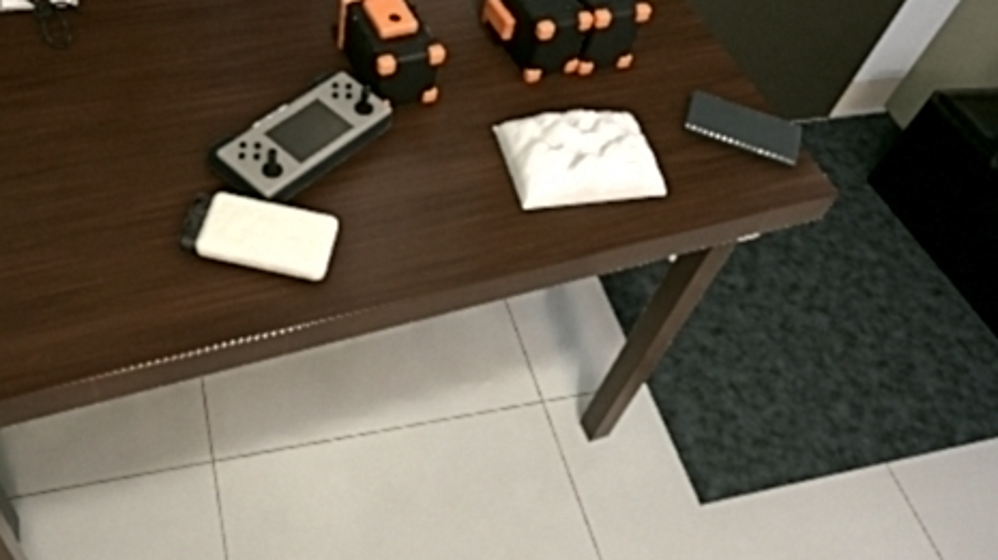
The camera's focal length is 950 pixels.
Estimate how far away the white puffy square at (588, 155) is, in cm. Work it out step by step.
True span: about 16.3 cm
Endpoints: (509, 163), (647, 150)
Span in the image = sqrt((647 - 509)^2 + (163 - 150)^2) = 139 px
Depth = focal length * true span / span in the image = 950 * 16.3 / 139 = 111.4 cm
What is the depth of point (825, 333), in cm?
191.4
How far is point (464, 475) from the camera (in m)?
1.644
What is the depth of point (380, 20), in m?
1.087
